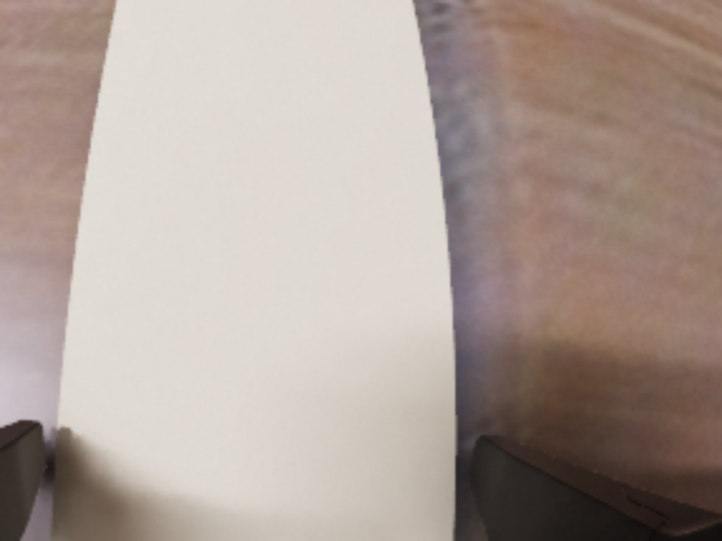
What's the straight distance from pixel (106,406) over to pixel (235,494)? (Unit: mm) Reply in plain English.
About 31 mm apart.

What's the depth to pixel (99,207)? (Unit: mm) Reply in plain English.
Roughly 116 mm from the viewpoint.

For this image, determine the depth of pixel (33,16). (Unit: mm) Reply in plain English.
Approximately 132 mm.

Pixel (245,111) is further than pixel (106,406) by how much? (Unit: mm) Reply in plain English.
Just about 28 mm.

What's the depth of pixel (426,519) in this frame? (Unit: mm) Reply in plain English.
About 112 mm from the camera.

Determine the additional camera distance of pixel (713,6) over pixel (235,494). (Unit: mm) Reply in plain English.
Looks like 102 mm.

How much distance lies between pixel (713,6) and pixel (245,111), point to point? (Unit: mm) Reply in plain English.
About 215 mm, straight-line.

